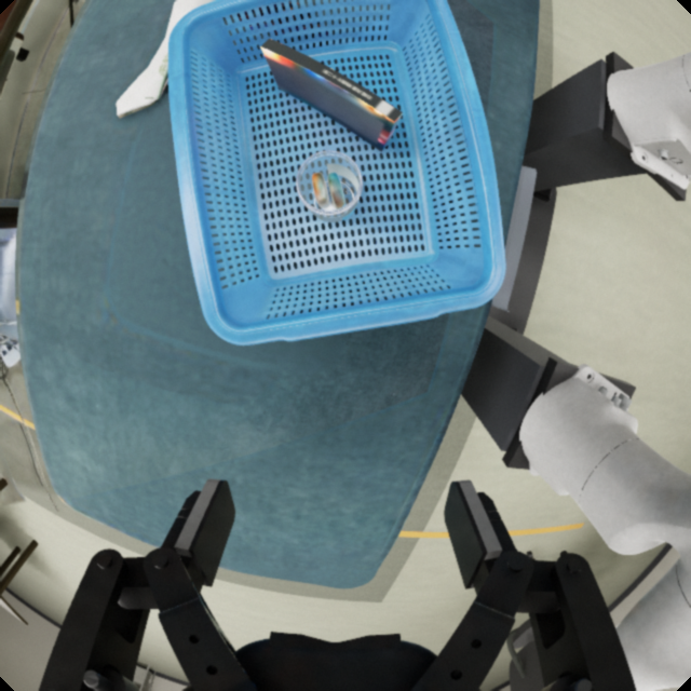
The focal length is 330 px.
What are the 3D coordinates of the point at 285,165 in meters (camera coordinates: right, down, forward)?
(-0.065, -0.195, 0.317)

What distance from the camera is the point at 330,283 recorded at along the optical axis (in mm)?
333

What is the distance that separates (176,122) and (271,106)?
126 mm

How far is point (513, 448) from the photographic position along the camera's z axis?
16.62 inches

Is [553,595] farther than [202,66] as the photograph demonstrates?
No

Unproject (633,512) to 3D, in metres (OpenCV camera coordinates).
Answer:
(0.268, 0.156, 0.195)

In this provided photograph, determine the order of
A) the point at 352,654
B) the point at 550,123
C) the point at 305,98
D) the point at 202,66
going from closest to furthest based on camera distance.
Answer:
the point at 352,654 < the point at 202,66 < the point at 305,98 < the point at 550,123

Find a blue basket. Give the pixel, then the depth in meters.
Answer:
(479, 279), 0.271 meters

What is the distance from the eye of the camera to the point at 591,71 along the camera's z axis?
282 mm

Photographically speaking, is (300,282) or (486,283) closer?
(486,283)

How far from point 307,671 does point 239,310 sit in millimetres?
278

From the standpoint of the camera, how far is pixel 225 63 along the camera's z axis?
252 mm

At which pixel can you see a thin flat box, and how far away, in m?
[353,110], 0.246 m

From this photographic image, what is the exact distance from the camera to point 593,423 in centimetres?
30.6

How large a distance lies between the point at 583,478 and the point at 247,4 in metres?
0.593

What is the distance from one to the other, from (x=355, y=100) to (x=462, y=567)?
312 millimetres

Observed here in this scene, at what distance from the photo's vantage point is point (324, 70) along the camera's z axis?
0.680 ft

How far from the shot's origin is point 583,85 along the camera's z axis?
1.009ft

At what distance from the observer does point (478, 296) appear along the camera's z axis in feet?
0.875
